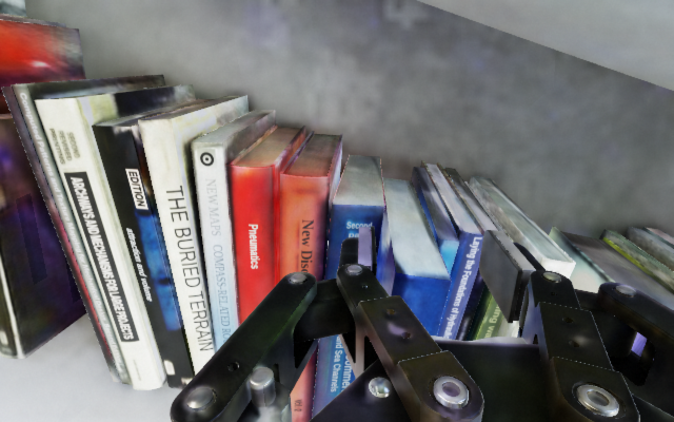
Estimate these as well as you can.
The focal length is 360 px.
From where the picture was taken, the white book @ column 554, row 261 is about 20.2 cm away.
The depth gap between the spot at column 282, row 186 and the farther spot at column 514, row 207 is 5.4 cm.
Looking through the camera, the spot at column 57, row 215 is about 24.4 cm away.
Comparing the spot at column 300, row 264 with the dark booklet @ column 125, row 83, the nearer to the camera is the spot at column 300, row 264.
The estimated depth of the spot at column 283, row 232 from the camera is 24.0 cm.
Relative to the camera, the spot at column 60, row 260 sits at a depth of 31.1 cm.
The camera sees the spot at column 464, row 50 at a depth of 33.4 cm.
